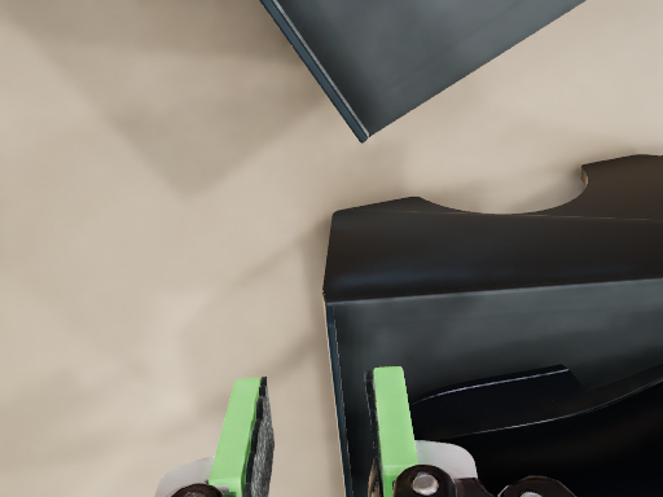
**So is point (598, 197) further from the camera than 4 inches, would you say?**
yes

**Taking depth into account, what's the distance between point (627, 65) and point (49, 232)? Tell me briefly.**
9.4 inches or so.

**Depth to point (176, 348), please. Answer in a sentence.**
The depth is 9.9 inches.

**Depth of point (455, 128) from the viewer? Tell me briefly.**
Approximately 9.5 inches.

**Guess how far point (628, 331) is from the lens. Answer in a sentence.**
It's about 7.5 inches away.

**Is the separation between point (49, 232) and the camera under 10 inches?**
yes

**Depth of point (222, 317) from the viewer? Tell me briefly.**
Estimated at 9.9 inches.

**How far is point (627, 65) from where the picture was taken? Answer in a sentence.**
Point (627, 65) sits about 9.8 inches away.

